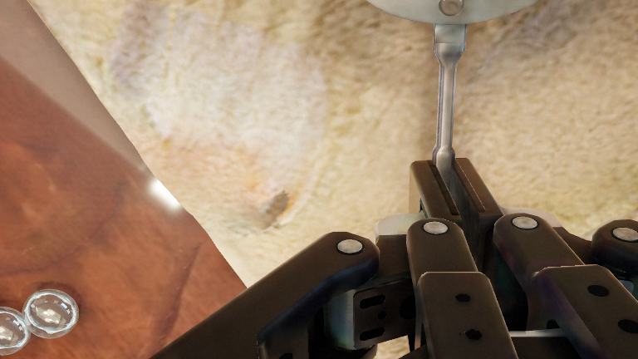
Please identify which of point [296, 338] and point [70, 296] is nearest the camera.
point [296, 338]
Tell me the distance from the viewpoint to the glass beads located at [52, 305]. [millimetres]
212 millimeters
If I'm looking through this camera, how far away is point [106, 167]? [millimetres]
199 millimeters
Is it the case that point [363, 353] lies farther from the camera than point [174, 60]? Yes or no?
no
